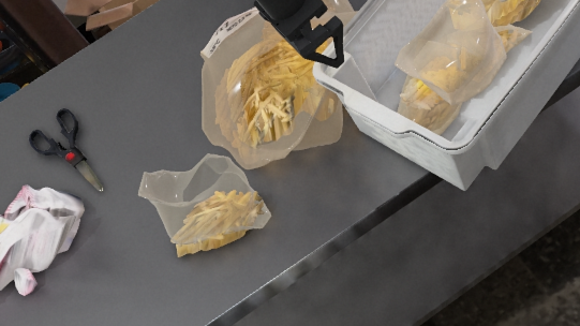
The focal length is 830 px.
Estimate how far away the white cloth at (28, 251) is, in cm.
128.1
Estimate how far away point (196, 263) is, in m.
1.242
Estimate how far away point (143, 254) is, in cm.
127.7
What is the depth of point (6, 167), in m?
1.459
